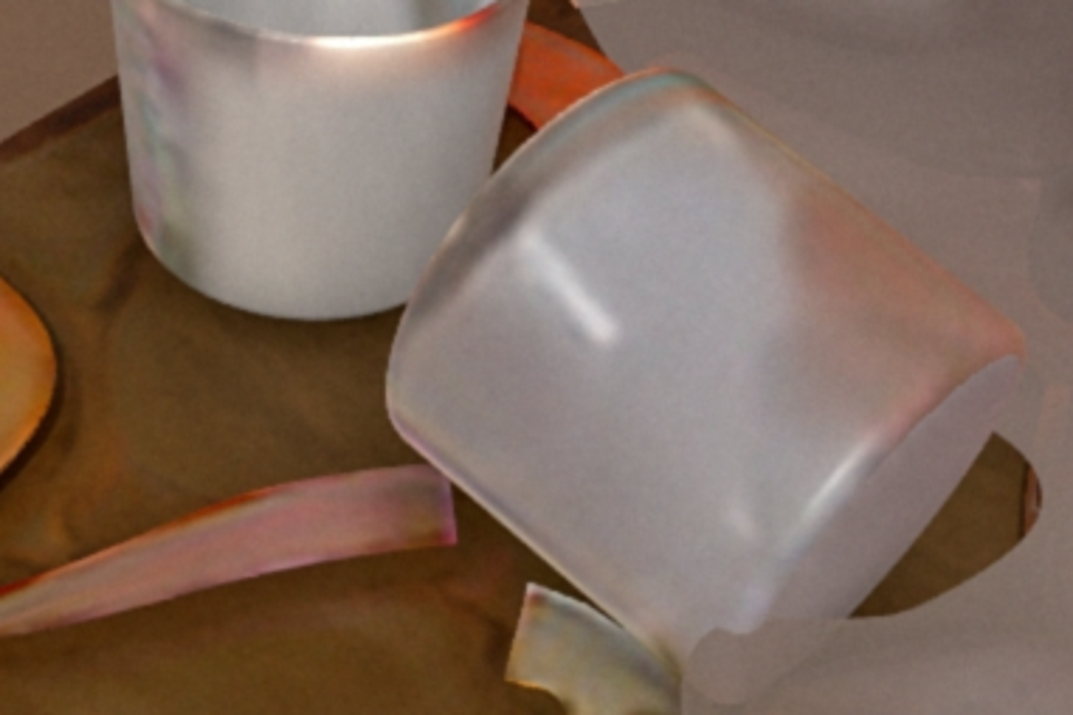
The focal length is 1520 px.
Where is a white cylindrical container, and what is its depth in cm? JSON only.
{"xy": [271, 15], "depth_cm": 18.1}
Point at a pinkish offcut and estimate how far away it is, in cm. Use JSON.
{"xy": [176, 558], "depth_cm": 13.5}
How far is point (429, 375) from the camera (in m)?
0.126
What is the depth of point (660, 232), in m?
0.119
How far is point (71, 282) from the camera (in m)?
0.164
